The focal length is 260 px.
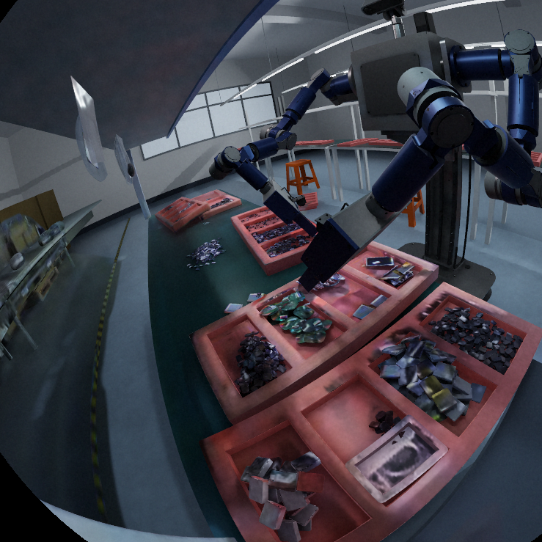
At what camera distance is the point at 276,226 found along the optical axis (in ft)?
2.838

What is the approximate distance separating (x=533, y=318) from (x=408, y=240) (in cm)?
119.8

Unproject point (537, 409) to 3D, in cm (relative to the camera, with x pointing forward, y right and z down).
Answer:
(18.7, 35.7, 22.1)

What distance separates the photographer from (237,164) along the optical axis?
60.6 cm

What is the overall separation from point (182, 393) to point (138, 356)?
54.52 inches

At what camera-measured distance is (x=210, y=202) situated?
1432 millimetres

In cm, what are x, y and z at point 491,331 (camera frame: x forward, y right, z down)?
(30.2, 34.5, 11.2)

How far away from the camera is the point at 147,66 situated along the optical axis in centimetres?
23.6

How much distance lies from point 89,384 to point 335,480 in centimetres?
181.0

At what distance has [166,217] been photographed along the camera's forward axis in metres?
1.319

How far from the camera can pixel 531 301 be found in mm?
957

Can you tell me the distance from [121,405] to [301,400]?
4.596 ft

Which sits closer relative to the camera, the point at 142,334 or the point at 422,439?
the point at 422,439

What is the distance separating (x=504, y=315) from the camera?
0.296 m

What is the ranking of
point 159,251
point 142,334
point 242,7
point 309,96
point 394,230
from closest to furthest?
point 242,7 < point 309,96 < point 159,251 < point 142,334 < point 394,230

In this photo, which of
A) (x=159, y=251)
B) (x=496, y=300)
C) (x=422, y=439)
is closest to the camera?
(x=422, y=439)

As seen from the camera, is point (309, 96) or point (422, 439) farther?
point (309, 96)

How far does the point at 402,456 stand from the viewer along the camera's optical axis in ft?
0.703

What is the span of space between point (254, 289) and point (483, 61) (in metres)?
0.780

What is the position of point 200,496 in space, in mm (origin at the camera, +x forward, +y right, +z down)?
(248, -106, 300)

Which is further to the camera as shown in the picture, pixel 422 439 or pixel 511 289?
pixel 511 289

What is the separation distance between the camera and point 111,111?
385mm

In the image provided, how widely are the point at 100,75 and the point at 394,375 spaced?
533 mm
